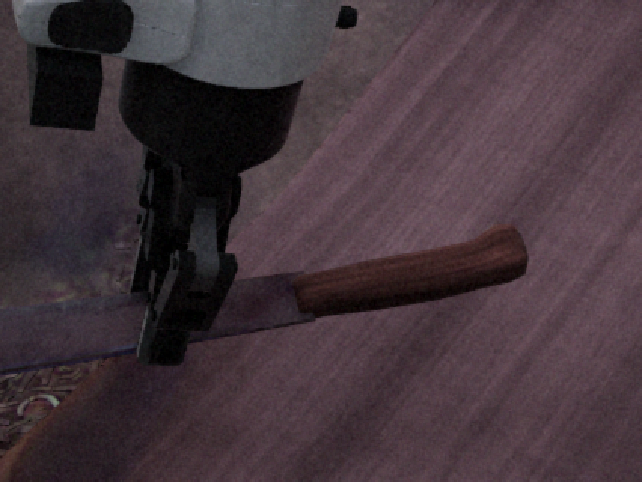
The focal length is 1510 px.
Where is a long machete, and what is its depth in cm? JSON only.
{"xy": [288, 292], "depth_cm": 73.2}
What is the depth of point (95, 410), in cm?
75.7
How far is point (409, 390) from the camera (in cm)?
75.6
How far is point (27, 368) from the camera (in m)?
0.709
